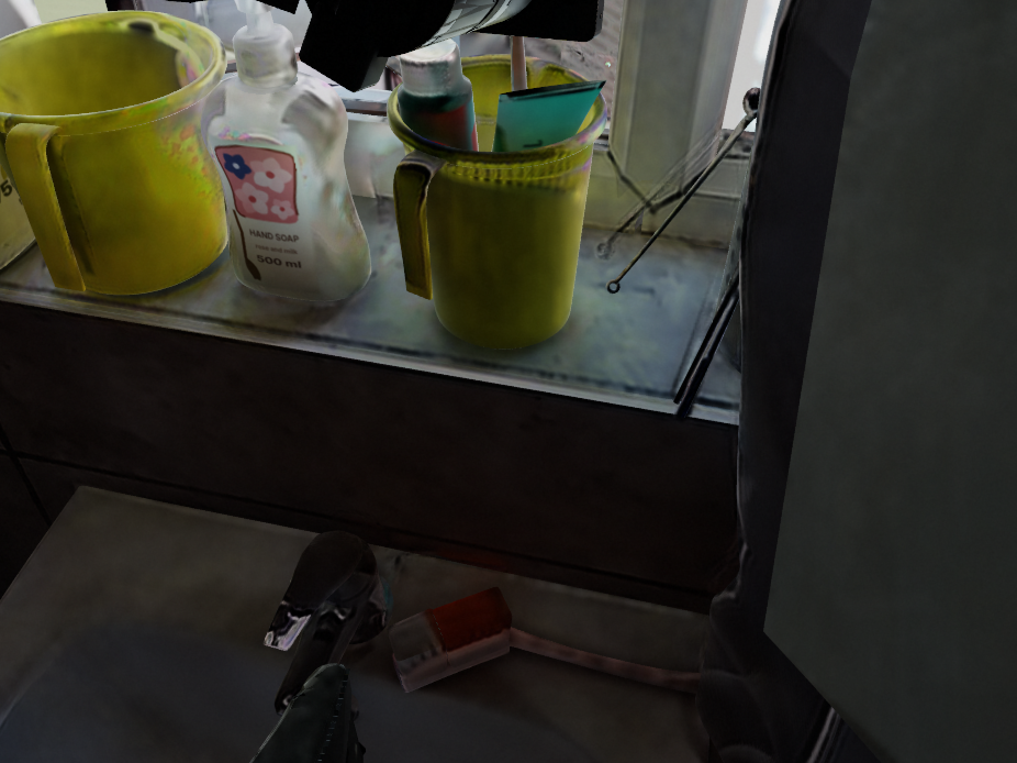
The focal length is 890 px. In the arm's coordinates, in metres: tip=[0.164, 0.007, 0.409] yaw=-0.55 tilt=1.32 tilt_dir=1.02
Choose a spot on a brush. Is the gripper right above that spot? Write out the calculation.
Brush: at (436, 648)
Where the gripper would land: below the image
Gap right in the image ~ -0.054 m
Gap up in the image ~ 0.219 m
Image right, in the arm's axes = (cos(yaw), sin(yaw)) = (cos(-0.55), sin(-0.55)) = (0.853, -0.523)
Image up, in the arm's axes = (-sin(yaw), cos(yaw)) = (0.523, 0.853)
Move = gap right * image right + gap up * image up = -0.054 * (0.853, -0.523) + 0.219 * (0.523, 0.853) = (0.068, 0.215) m
New position = tip + move = (0.164, 0.007) + (0.068, 0.215) = (0.232, 0.222) m
Length of the move = sqrt(0.068**2 + 0.215**2) = 0.225 m
Lined up (within 0.02 m)? 0.225 >= 0.02, so no
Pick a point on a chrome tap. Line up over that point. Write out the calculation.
Chrome tap: at (353, 588)
Where the gripper would land: below the image
Gap right in the image ~ -0.105 m
Gap up in the image ~ 0.243 m
Image right, in the arm's axes = (cos(yaw), sin(yaw)) = (cos(-0.55), sin(-0.55)) = (0.853, -0.523)
Image up, in the arm's axes = (-sin(yaw), cos(yaw)) = (0.523, 0.853)
Move = gap right * image right + gap up * image up = -0.105 * (0.853, -0.523) + 0.243 * (0.523, 0.853) = (0.038, 0.262) m
New position = tip + move = (0.164, 0.007) + (0.038, 0.262) = (0.202, 0.269) m
Length of the move = sqrt(0.038**2 + 0.262**2) = 0.265 m
Lined up already (within 0.02 m)? 0.265 >= 0.02, so no
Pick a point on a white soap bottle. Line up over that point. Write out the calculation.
White soap bottle: at (310, 227)
Where the gripper would land: below the image
Gap right in the image ~ -0.123 m
Gap up in the image ~ 0.358 m
Image right, in the arm's axes = (cos(yaw), sin(yaw)) = (cos(-0.55), sin(-0.55)) = (0.853, -0.523)
Image up, in the arm's axes = (-sin(yaw), cos(yaw)) = (0.523, 0.853)
Move = gap right * image right + gap up * image up = -0.123 * (0.853, -0.523) + 0.358 * (0.523, 0.853) = (0.082, 0.370) m
New position = tip + move = (0.164, 0.007) + (0.082, 0.370) = (0.246, 0.377) m
Length of the move = sqrt(0.082**2 + 0.370**2) = 0.379 m
Lined up already (within 0.02 m)? 0.379 >= 0.02, so no
